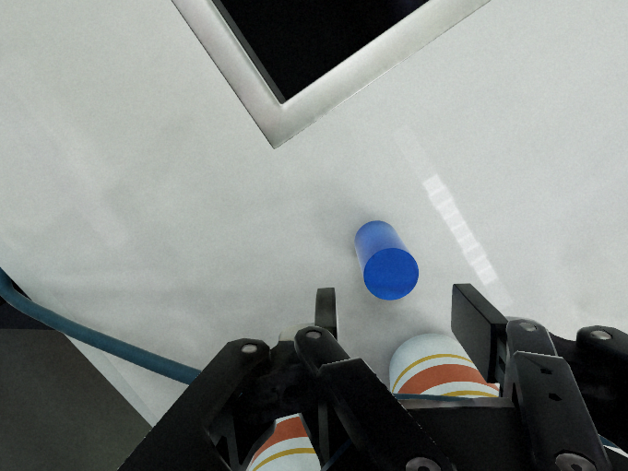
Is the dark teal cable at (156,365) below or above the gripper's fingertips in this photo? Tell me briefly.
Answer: In the photo, the dark teal cable at (156,365) is below the gripper's fingertips.
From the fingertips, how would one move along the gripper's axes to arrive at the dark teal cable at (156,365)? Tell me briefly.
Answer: Move the gripper 11.5 centimetres left, 4.7 centimetres down and 3.2 centimetres forward.
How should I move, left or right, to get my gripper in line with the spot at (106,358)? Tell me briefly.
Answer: Pretty sure it's left.
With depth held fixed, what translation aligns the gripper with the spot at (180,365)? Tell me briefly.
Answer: 10.2 centimetres left and 4.6 centimetres down, roughly.
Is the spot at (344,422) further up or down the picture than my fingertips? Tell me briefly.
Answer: The spot at (344,422) is further down in the picture.
